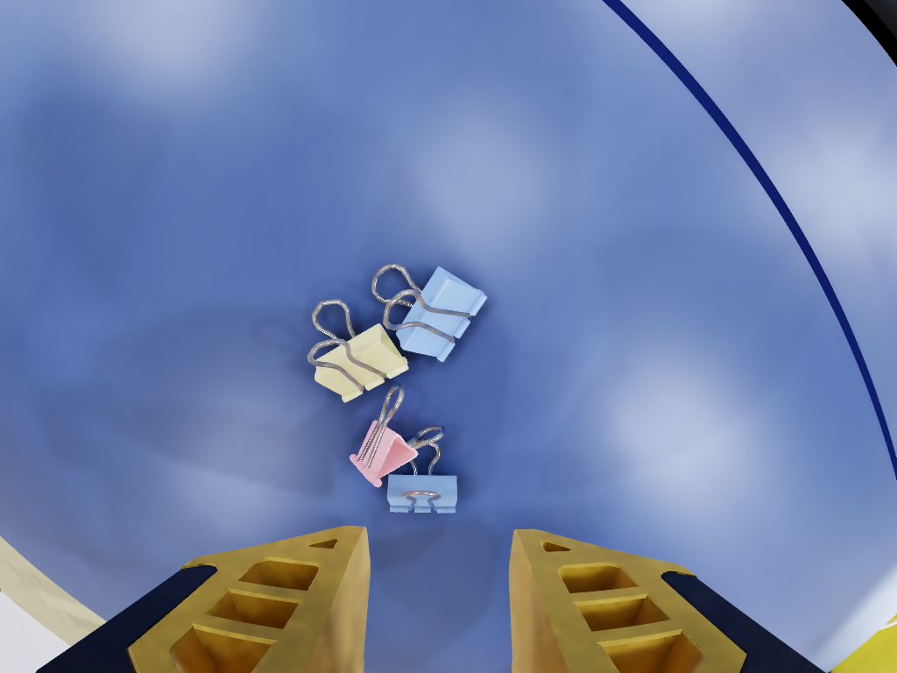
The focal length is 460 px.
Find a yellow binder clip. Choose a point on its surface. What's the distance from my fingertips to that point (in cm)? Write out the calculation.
Where the fingertips would meet: pixel (440, 544), depth ≈ 8.9 cm
Yellow binder clip: pixel (334, 368), depth ≈ 7.7 cm
Forward = object depth - fingertip depth = 7.7 - 8.9 = -1.2 cm
Right of the fingertips ≈ -1.8 cm
Down from the fingertips ≈ -3.8 cm
Straight-line distance = sqrt(forward^2 + right^2 + down^2) = sqrt((-1.2)^2 + (-1.8)^2 + (-3.8)^2) = 4.4 cm
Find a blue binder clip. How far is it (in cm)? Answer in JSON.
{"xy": [431, 492], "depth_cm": 8.3}
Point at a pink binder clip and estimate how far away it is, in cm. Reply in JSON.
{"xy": [377, 458], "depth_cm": 8.0}
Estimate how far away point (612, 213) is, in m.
0.078
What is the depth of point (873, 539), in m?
0.125
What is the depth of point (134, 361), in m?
0.086
